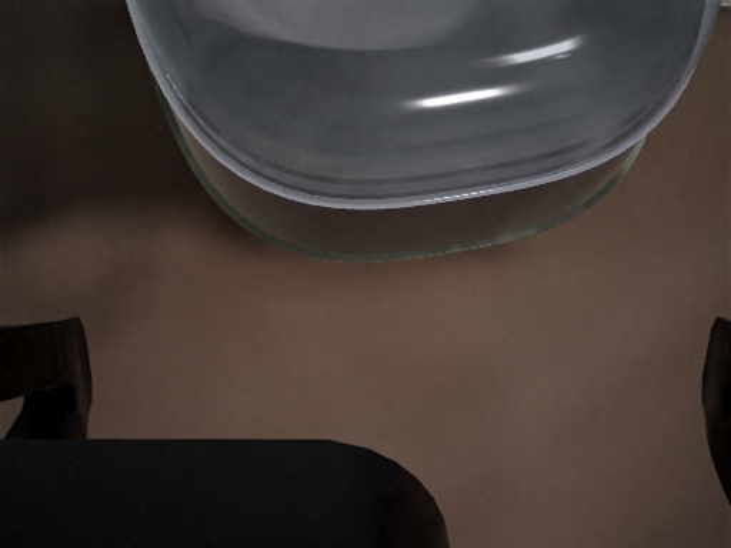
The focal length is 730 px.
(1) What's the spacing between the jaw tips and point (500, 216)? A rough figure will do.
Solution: About 3 cm straight-line.
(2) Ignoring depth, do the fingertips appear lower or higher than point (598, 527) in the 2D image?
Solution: In the 2D image, the fingertips appear higher than point (598, 527).
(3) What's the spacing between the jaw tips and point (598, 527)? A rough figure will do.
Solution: About 9 cm straight-line.
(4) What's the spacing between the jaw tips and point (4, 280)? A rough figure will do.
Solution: About 12 cm straight-line.
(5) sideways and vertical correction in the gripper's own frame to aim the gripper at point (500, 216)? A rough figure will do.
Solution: You'd move 2 cm right and 2 cm up.
